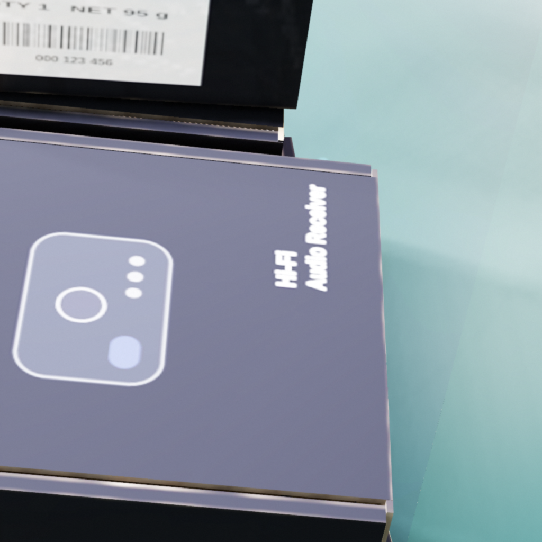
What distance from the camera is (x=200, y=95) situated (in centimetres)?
40.9

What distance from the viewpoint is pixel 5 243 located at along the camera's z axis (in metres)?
0.368

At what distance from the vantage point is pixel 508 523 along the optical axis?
0.468 m

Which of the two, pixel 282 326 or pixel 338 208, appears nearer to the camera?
pixel 282 326

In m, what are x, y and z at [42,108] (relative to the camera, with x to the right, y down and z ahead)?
(-0.054, -0.038, 0.406)

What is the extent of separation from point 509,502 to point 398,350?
62 mm

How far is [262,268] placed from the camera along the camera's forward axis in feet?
1.220

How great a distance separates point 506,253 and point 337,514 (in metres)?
0.239

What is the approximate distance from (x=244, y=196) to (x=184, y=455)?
79 millimetres

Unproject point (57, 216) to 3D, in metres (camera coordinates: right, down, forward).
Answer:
(-0.046, -0.012, 0.376)

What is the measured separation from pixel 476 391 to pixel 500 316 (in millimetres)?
34

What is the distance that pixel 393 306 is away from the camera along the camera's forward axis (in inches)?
20.69

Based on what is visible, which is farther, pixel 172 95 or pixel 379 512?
pixel 172 95

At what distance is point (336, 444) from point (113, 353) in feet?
0.161

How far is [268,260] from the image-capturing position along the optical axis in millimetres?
374

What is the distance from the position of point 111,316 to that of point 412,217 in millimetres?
218

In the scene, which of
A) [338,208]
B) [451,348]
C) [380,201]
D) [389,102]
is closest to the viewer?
[338,208]

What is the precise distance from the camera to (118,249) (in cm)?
37.1

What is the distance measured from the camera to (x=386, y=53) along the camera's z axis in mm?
623

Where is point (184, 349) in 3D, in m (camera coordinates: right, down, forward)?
(-0.018, 0.016, 0.351)

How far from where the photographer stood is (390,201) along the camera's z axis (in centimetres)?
56.2

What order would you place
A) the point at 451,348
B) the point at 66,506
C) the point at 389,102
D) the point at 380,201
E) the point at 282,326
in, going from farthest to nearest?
the point at 389,102
the point at 380,201
the point at 451,348
the point at 282,326
the point at 66,506

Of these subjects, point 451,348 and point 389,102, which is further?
point 389,102
